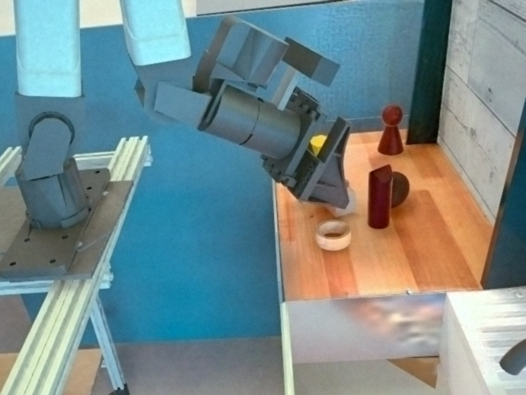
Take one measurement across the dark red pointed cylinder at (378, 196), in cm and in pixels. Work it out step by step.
Actual size ≈ 2.6 cm
Opposite edges: (367, 196), (391, 197)
Size in the image = √((391 - 367)² + (197 - 196)²) = 24 px
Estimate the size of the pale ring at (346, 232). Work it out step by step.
Actual size ≈ 4.0 cm
Opposite edges: (315, 234), (350, 234)
Size in the image = 350 - 315 = 35 px
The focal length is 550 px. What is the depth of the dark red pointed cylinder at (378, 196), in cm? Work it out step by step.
Distance = focal length × actual size / size in the image = 550 × 2.6 / 24 = 59.6 cm
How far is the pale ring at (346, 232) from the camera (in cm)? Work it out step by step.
Distance = focal length × actual size / size in the image = 550 × 4.0 / 35 = 62.9 cm
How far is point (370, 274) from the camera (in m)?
0.596
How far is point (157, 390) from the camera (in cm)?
118.3
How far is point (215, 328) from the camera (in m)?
1.274
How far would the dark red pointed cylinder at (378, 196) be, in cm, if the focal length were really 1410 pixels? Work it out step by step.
Distance = focal length × actual size / size in the image = 1410 × 2.6 / 24 = 152.8 cm
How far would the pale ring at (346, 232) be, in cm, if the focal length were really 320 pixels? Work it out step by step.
Distance = focal length × actual size / size in the image = 320 × 4.0 / 35 = 36.6 cm
